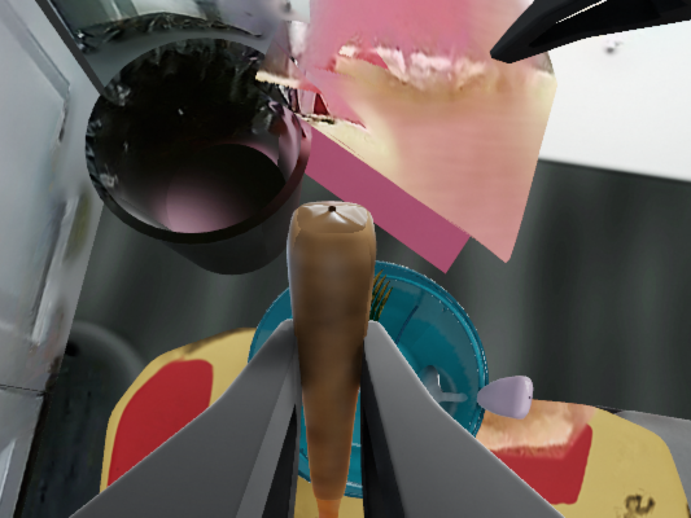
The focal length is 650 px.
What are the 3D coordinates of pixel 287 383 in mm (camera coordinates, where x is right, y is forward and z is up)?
(-8, 90, -17)

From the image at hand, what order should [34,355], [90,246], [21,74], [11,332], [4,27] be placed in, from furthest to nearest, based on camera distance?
[90,246]
[34,355]
[11,332]
[21,74]
[4,27]

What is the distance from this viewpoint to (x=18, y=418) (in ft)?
2.659

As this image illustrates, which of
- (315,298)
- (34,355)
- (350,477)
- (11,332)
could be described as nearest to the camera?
(315,298)

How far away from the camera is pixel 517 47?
0.267m

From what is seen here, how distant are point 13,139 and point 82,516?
0.752m

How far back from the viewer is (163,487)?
6.1 centimetres

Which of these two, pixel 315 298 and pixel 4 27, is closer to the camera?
pixel 315 298

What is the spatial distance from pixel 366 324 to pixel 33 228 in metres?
0.779

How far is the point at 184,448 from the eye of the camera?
0.224 feet

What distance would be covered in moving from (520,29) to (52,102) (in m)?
0.682

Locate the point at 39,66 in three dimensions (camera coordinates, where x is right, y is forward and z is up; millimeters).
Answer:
(-351, 740, 221)

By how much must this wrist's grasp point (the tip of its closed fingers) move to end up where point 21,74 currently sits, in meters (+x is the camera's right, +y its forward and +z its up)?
(-0.352, 0.589, 0.218)

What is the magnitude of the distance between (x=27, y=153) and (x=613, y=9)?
67.7cm

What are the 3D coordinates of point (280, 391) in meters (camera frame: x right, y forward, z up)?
(-0.008, 0.083, -0.017)

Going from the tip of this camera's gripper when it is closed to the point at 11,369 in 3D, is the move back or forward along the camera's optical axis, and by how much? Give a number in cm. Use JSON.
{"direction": "forward", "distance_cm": 65.8}

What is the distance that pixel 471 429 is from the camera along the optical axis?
1.140ft

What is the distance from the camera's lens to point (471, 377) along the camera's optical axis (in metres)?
0.366

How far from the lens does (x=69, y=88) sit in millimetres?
817

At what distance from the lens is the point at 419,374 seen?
17.37 inches

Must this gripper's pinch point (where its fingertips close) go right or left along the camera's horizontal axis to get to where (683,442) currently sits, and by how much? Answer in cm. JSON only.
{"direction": "right", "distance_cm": 42.3}

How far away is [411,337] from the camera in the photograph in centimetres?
43.9

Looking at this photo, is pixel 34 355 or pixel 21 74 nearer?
pixel 21 74

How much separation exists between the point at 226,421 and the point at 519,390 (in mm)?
254

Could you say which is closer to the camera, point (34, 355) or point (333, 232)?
point (333, 232)

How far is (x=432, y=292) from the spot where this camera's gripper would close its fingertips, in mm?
256
